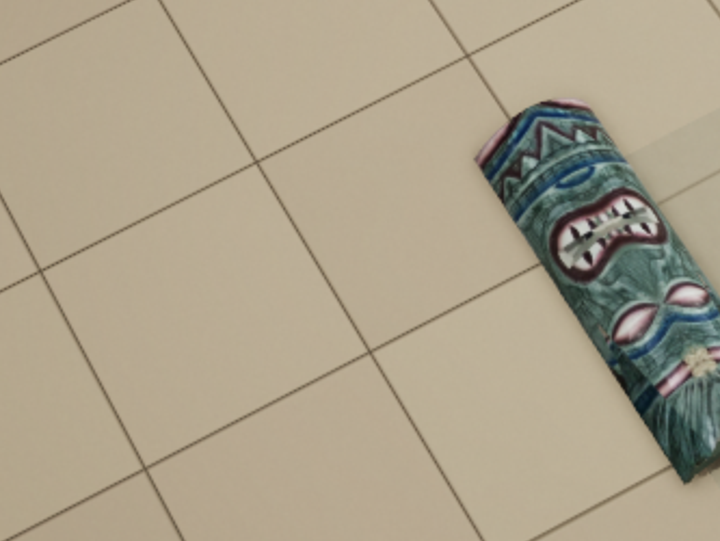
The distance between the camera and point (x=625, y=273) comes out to 3.11 meters.
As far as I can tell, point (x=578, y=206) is 3.15 meters from the camera.
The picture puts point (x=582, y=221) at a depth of 3.15 meters.
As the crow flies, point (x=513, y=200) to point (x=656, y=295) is 0.23 meters.
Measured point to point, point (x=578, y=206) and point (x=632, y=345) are 0.19 meters apart.
